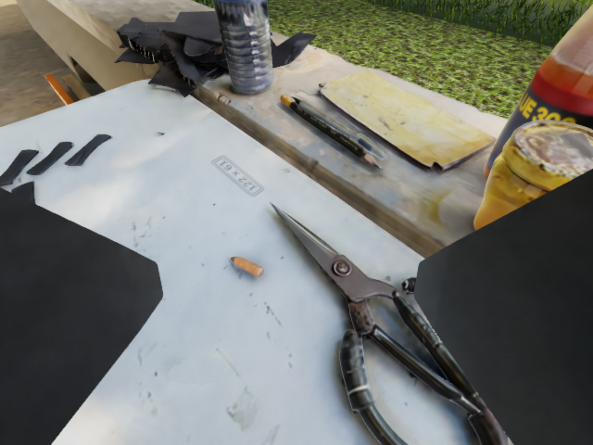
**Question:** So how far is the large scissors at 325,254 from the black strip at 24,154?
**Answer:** 372 mm.

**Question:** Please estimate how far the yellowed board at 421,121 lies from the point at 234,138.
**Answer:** 212 mm.

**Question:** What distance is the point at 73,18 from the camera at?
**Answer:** 817 mm.

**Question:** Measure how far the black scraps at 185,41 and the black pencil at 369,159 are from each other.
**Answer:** 332 mm.

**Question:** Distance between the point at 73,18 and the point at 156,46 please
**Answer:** 585 mm.

